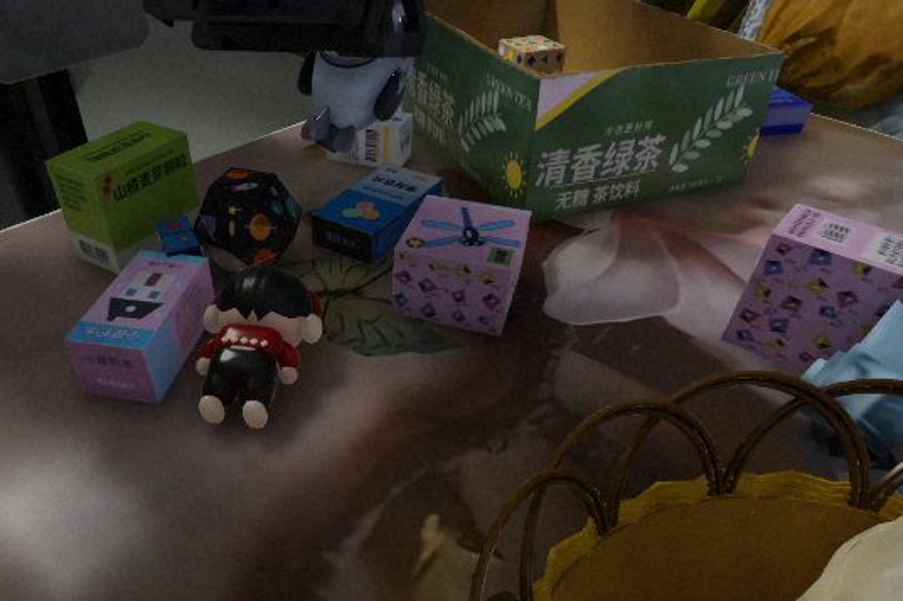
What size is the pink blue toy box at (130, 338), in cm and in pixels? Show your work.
Physical span ~ 9.3 cm
Edge pixels: (97, 393), (182, 254)
Apparent span = sqrt((182 - 97)**2 + (393 - 254)**2) = 163 px
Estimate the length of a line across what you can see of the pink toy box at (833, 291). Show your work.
Physical span ~ 8.2 cm
Edge pixels: (796, 371), (865, 223)
Apparent span = sqrt((865 - 796)**2 + (371 - 223)**2) = 163 px
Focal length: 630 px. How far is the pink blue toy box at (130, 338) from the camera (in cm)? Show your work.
Distance from the camera = focal length * physical span / apparent span = 630 * 9.3 / 163 = 35.9 cm
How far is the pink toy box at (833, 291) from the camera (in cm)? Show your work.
Distance from the camera = focal length * physical span / apparent span = 630 * 8.2 / 163 = 31.7 cm
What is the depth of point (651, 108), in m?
0.45
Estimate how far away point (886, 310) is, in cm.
30.4
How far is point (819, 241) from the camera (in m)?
0.32
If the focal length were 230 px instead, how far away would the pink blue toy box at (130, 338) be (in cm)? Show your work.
Distance from the camera = focal length * physical span / apparent span = 230 * 9.3 / 163 = 13.1 cm
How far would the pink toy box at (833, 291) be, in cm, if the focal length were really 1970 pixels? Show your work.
Distance from the camera = focal length * physical span / apparent span = 1970 * 8.2 / 163 = 99.1 cm
